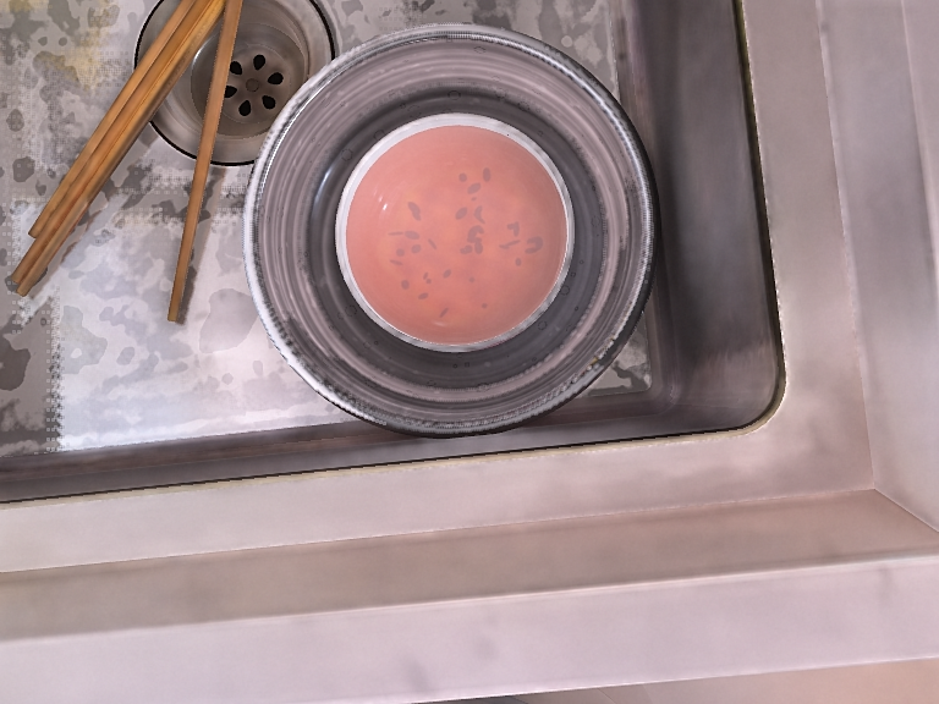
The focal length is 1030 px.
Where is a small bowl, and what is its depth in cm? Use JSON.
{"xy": [501, 223], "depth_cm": 54.9}
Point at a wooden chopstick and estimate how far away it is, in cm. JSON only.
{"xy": [168, 50], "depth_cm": 57.4}
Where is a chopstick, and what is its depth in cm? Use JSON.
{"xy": [163, 89], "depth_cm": 57.3}
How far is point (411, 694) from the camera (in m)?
0.318
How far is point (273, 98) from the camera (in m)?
0.621
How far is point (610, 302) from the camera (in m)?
0.530
